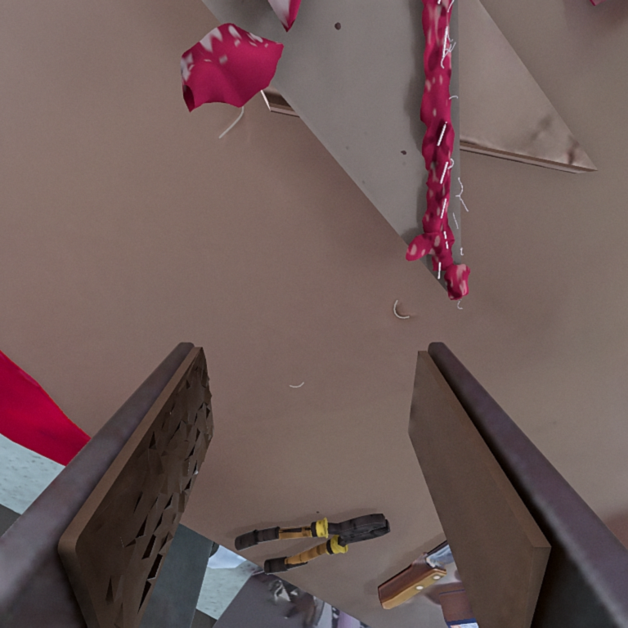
nearest to cam (the angular board at (x=353, y=58)|the pliers at (x=316, y=528)) - the angular board
direct distance the pliers at (x=316, y=528)–the kitchen knife at (x=441, y=557) - 15.1 cm
camera range to the kitchen knife at (x=441, y=557) - 38.4 cm
the spot at pixel (x=544, y=99) distance from viewpoint - 16.1 cm
the spot at pixel (x=177, y=509)-the spot at pixel (x=186, y=55) closer to camera - the spot at pixel (x=177, y=509)
the spot at pixel (x=378, y=77) camera range - 14.4 cm
est. distance the angular board at (x=353, y=58) to the spot at pixel (x=177, y=509) - 16.6 cm
distance camera to the spot at pixel (x=536, y=159) - 17.7 cm
